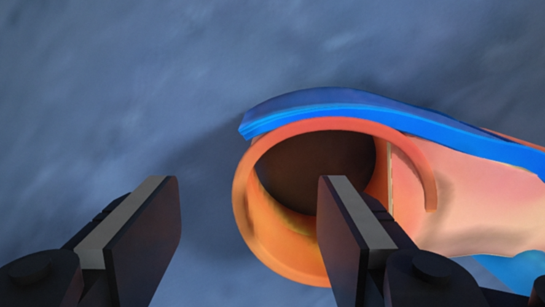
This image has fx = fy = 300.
Looking at this frame, how far are the fingertips from the surface at (366, 136)? Reply in plain English.
Answer:
The distance from the fingertips to the surface at (366, 136) is 0.101 m.
Gripper-to-surface at (479, 141) alignment offset, please. Reply in plain English.
Answer:
Centering the claw on the surface at (479, 141) means moving it 0.078 m to the right and 0.015 m up.
In the left-right direction, how far is the surface at (29, 194) from the fingers? Reply in plain English.
Answer:
The left/right displacement of the surface at (29, 194) relative to the tool tip is 0.129 m to the left.
How far ahead of the fingertips is the surface at (29, 194), measured along the gripper's pointing direction? Reply in plain English.
Answer:
The remaining forward travel before the fingers are even with the surface at (29, 194) is 0.080 m.
